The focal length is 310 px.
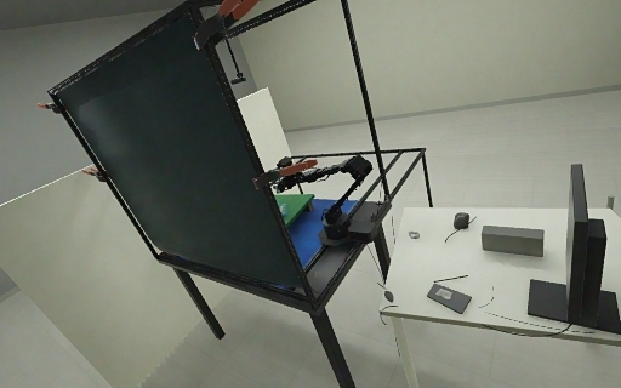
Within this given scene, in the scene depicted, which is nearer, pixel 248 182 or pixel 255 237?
pixel 248 182

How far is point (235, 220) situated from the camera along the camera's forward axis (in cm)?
116.4

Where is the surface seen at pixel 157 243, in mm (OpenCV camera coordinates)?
(-888, 284, 1802)

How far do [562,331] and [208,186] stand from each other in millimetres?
1163

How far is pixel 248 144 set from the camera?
0.864m

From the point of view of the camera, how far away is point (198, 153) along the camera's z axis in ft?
3.507

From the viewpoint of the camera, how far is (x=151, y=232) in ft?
5.750

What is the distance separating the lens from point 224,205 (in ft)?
3.782

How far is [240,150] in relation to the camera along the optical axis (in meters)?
0.936

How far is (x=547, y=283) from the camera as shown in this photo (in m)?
0.972

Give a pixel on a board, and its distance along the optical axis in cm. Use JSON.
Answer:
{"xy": [292, 209], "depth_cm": 173.1}

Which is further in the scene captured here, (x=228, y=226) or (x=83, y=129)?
(x=83, y=129)

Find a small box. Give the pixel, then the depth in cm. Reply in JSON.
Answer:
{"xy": [517, 243], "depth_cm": 109.3}

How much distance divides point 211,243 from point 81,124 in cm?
86.6

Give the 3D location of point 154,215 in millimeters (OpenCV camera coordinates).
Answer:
(-796, 108, 1590)

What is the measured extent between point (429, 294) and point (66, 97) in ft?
5.796

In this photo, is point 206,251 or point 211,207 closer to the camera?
point 211,207

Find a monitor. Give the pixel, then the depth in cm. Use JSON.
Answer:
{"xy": [582, 274], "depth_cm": 73.4}

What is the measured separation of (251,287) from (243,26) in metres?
1.178

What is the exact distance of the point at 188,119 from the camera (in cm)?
99.7
